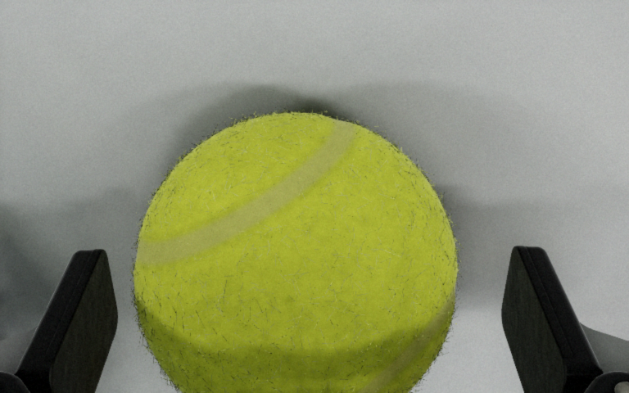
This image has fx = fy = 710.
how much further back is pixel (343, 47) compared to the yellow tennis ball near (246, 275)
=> ~1.6 in
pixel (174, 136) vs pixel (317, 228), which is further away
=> pixel (174, 136)
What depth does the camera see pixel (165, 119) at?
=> ~6.7 in
